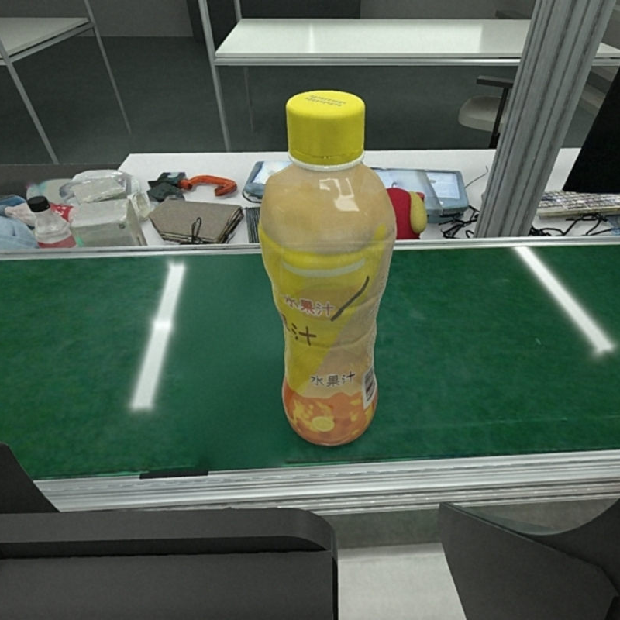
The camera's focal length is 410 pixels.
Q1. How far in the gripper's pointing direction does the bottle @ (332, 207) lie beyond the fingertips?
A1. about 62 millimetres

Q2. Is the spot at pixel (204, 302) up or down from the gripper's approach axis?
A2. down

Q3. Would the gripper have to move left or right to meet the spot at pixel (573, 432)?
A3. right

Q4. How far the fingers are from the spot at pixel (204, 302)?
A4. about 297 millimetres

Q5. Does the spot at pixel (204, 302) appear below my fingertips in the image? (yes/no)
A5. no

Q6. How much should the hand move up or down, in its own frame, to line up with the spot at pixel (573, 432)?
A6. down 74 millimetres

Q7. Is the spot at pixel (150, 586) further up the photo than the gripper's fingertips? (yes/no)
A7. no

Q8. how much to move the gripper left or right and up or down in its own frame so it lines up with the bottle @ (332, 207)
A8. left 1 millimetre / up 101 millimetres

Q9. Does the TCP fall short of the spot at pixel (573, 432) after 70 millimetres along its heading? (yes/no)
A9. yes

